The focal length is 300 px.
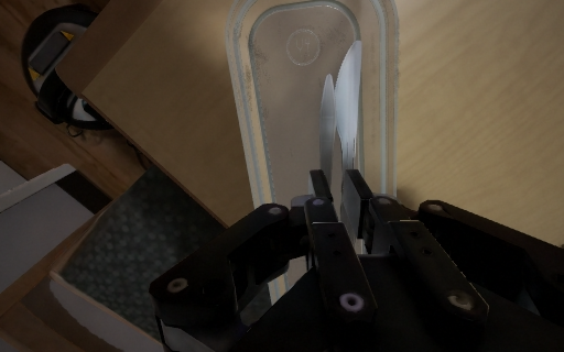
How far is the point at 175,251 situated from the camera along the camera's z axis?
0.58 metres

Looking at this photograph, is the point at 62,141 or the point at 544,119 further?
the point at 62,141

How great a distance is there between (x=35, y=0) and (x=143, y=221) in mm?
772

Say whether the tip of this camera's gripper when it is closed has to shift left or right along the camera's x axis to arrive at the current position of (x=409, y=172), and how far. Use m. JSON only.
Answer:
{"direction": "right", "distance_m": 0.066}

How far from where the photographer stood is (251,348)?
6.9 cm

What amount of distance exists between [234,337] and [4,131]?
127.2 centimetres

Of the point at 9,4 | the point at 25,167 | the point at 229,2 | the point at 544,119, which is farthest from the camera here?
the point at 25,167

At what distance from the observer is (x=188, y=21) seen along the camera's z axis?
0.18 meters

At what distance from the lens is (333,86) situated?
0.619 ft

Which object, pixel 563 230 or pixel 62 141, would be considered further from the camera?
pixel 62 141

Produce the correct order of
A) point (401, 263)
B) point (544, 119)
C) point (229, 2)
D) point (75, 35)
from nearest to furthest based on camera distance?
point (401, 263) < point (229, 2) < point (544, 119) < point (75, 35)

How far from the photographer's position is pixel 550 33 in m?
0.19

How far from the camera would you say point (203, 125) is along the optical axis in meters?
0.21

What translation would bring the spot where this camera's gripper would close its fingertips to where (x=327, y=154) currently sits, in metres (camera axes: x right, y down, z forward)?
(0.002, -0.020, 0.031)

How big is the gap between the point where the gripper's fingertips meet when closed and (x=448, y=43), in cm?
12.2

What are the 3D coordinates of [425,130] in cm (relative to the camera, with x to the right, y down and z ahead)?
(10.1, -3.2, 21.2)

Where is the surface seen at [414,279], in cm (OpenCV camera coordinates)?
(3.6, 2.8, 8.1)

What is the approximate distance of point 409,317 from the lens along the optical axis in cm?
7.3

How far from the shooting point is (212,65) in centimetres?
19.5

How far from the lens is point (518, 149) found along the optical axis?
0.22 meters

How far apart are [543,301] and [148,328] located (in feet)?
2.42

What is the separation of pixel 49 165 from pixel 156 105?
3.526ft

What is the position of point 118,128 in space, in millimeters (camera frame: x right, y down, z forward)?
(-114, -33, 209)

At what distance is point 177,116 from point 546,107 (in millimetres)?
254

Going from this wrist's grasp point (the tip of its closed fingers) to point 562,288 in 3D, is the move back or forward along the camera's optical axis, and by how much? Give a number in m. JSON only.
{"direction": "back", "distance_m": 0.092}

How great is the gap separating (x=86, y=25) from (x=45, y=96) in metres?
0.18

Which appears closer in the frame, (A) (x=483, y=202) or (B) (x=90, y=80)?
(B) (x=90, y=80)
